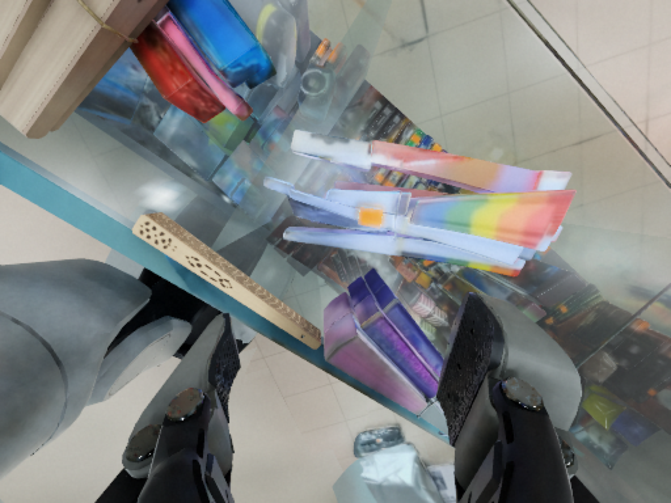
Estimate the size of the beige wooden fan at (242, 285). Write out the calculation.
True span ~ 20.2 cm
Edges: (139, 217), (320, 338)
Span in the image = sqrt((320 - 139)**2 + (338 - 217)**2) = 218 px
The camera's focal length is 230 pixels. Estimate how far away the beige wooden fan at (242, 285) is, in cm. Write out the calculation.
Distance from the camera = focal length * true span / span in the image = 230 * 20.2 / 218 = 21.3 cm
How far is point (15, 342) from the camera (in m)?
0.250
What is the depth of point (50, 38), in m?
0.120
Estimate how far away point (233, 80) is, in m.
0.166
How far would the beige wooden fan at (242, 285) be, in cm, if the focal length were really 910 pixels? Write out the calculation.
Distance from the camera = focal length * true span / span in the image = 910 * 20.2 / 218 = 84.3 cm
